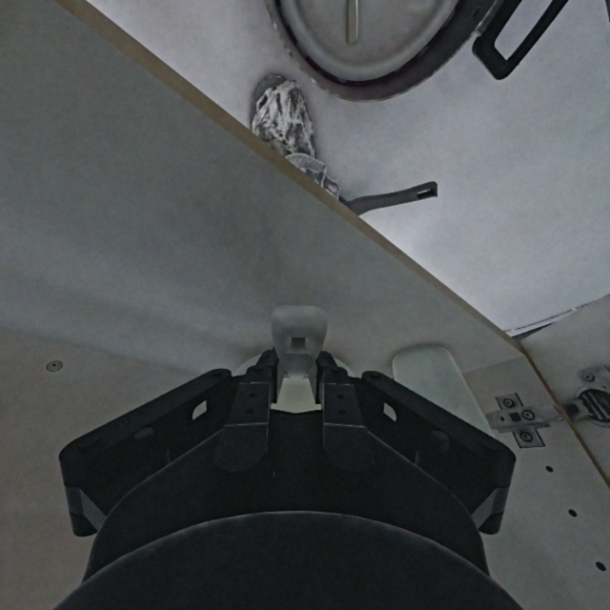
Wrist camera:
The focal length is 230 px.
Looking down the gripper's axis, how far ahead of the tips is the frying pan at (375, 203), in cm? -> 31 cm
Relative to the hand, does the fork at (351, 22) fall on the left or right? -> right
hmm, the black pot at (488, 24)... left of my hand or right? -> right
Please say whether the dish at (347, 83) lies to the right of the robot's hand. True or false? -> true
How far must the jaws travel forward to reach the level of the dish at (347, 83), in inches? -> 9 in
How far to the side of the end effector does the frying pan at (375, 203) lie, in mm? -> right: 146 mm
